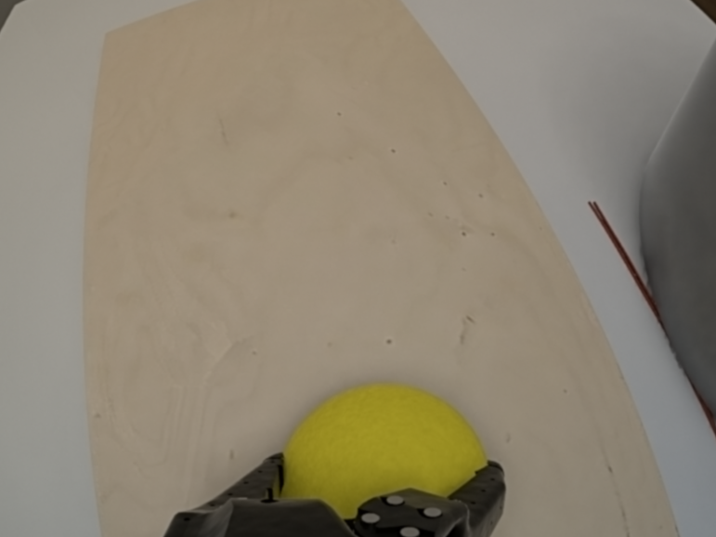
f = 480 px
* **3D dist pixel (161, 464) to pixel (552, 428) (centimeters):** 16.8
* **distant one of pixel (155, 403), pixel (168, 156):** pixel (168, 156)
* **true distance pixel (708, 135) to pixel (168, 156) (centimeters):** 28.6
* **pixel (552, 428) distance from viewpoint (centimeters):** 18.6
